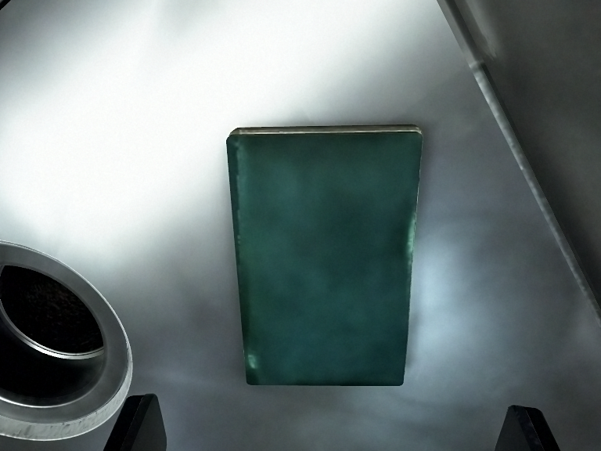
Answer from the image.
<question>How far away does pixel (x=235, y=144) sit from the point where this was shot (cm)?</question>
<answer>16.0 cm</answer>
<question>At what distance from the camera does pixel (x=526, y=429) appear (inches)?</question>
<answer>3.8 in</answer>
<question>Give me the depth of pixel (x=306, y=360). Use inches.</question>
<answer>7.7 in</answer>
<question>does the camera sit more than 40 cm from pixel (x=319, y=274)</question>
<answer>No</answer>
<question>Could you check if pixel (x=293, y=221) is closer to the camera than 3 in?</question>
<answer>No</answer>
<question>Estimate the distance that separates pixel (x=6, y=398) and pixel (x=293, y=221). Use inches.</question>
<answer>8.0 in</answer>
